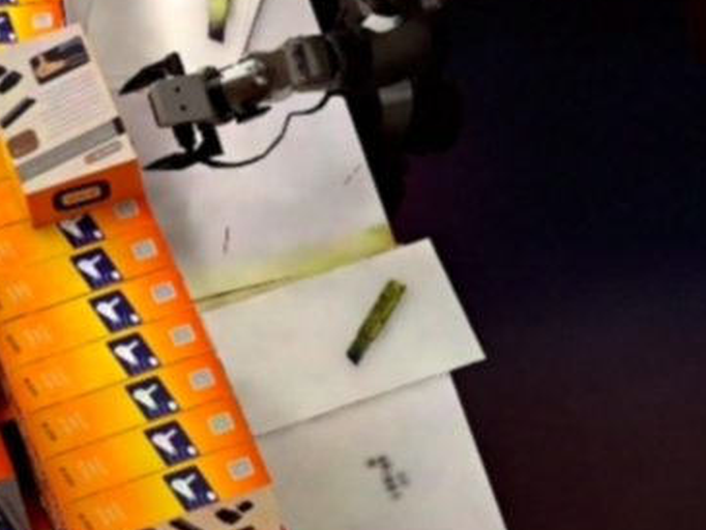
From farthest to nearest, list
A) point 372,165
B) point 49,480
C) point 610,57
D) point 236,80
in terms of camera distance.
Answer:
point 610,57 > point 372,165 > point 236,80 > point 49,480

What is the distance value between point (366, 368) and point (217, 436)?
0.608m

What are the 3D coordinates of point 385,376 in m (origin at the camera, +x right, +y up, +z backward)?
(0.034, -0.116, -4.480)

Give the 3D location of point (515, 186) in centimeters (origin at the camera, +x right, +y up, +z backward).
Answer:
(21.3, 10.3, -560.8)

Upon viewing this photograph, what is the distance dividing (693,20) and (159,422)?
1929 mm

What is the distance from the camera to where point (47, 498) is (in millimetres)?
4063

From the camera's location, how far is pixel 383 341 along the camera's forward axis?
14.792 feet

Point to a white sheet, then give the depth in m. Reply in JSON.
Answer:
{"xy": [279, 376], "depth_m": 4.494}

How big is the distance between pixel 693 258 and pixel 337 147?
0.953m

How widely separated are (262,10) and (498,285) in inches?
31.66

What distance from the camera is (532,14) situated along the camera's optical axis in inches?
228.32

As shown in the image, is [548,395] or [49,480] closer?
[49,480]

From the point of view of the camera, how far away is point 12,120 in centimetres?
408.1

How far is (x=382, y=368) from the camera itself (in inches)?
176.65

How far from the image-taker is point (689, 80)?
5710 millimetres

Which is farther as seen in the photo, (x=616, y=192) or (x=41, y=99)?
(x=616, y=192)

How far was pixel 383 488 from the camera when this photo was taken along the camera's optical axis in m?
4.395

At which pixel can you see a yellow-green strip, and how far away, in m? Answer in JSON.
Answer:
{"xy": [366, 339], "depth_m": 4.508}

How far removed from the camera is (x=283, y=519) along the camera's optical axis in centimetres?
438.4
